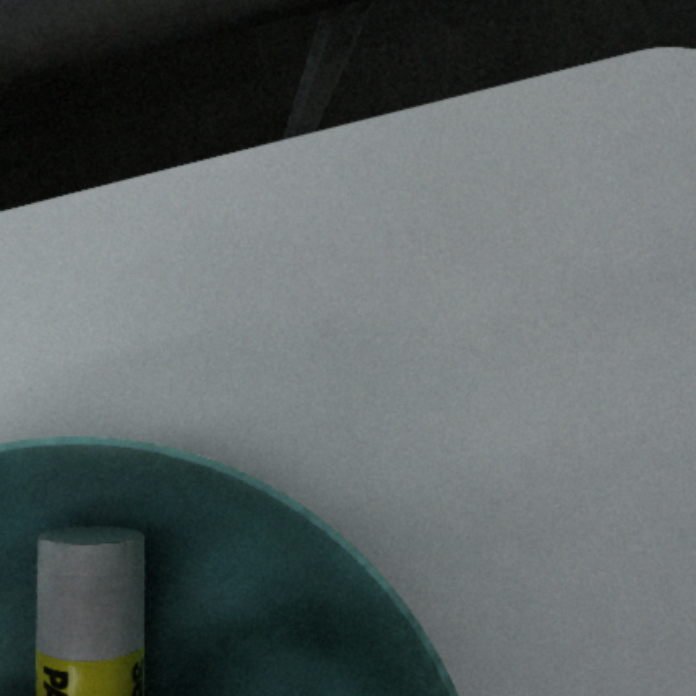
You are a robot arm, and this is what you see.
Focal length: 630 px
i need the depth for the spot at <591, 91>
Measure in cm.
The spot at <591, 91> sits about 25.0 cm away.

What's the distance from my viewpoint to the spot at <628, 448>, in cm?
It's roughly 23.7 cm from the lens.

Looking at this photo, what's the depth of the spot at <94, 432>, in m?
Roughly 0.184 m from the viewpoint.

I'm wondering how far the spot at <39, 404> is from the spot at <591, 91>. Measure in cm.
Close to 21.2 cm.

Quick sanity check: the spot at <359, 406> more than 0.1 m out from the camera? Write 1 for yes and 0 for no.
1

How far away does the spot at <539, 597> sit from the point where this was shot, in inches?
That's 8.7 in.

